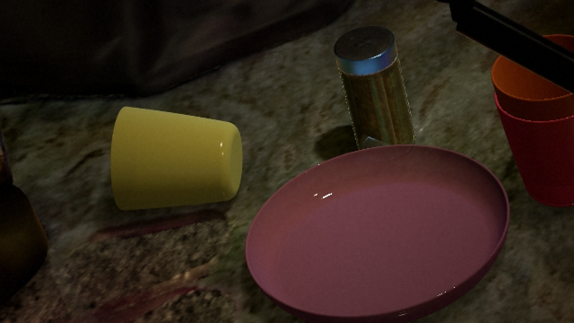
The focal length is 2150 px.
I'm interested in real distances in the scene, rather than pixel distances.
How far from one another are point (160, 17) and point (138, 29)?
24 millimetres

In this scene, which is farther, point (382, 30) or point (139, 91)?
point (139, 91)

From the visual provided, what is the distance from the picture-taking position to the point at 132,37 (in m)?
1.74

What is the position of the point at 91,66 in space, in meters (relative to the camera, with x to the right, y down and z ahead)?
(-0.157, -0.076, 1.726)

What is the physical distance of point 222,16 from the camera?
1.73 meters

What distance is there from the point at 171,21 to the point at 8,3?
0.428ft

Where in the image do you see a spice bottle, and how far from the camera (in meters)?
(387, 121), 1.551 meters

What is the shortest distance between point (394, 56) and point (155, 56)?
0.26 metres

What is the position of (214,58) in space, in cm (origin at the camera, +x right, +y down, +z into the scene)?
(-5.8, -8.2, 171.9)

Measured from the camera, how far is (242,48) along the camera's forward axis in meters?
1.72

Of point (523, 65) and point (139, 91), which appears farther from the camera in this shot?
point (139, 91)

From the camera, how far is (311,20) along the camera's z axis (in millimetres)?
1731

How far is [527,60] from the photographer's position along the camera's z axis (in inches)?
36.64

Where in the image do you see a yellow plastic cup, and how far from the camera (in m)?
[173, 173], 1.539 m

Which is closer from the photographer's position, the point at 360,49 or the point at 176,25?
the point at 360,49

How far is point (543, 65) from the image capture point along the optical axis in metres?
0.93

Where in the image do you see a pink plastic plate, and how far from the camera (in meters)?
(345, 264), 1.484 meters

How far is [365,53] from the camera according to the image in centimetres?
152.4

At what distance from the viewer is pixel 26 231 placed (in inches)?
61.20

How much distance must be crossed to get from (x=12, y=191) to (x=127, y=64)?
17.9 cm
